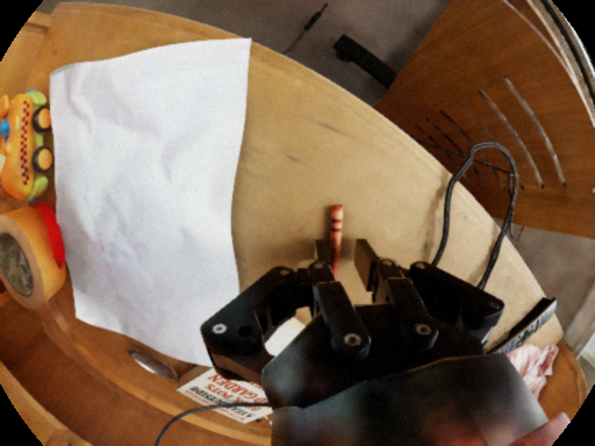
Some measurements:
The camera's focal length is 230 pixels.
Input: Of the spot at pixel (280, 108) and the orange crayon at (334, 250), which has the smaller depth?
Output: The spot at pixel (280, 108) is in front.
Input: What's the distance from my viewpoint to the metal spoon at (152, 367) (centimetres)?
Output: Around 21.6 centimetres.
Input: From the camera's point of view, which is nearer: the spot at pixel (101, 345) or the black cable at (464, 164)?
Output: Closer: the black cable at (464, 164)
